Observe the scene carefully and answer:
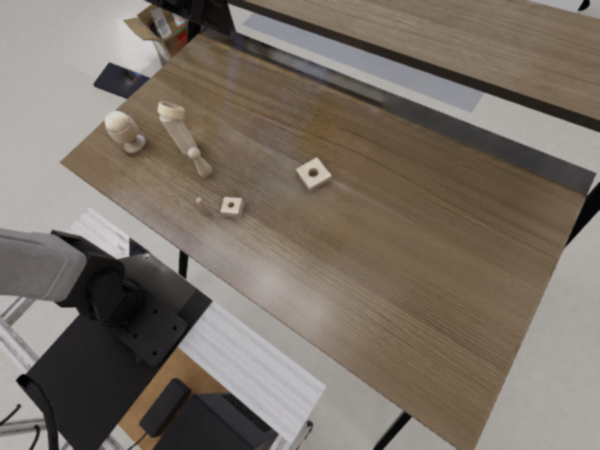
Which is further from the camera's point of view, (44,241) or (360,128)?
(360,128)

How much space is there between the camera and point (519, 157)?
1.804ft

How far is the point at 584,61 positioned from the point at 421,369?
1.466ft

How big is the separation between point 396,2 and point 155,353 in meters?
0.627

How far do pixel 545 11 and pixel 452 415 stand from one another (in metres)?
0.560

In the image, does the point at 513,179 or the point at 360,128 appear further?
the point at 360,128

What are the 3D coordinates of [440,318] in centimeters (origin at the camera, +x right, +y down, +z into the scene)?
(18.6, 12.4, 45.9)

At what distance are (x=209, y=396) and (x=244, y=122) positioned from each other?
57.6 centimetres

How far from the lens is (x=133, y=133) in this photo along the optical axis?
609 millimetres

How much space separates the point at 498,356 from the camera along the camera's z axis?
1.416 feet

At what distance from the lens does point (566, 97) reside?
0.422 m

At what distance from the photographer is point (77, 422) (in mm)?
458

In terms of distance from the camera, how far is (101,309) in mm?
408

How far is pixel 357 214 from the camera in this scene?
53.7 cm

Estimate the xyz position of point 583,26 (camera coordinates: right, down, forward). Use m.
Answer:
(0.385, -0.269, 0.468)

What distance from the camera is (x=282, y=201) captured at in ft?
1.845

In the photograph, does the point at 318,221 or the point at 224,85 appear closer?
the point at 318,221
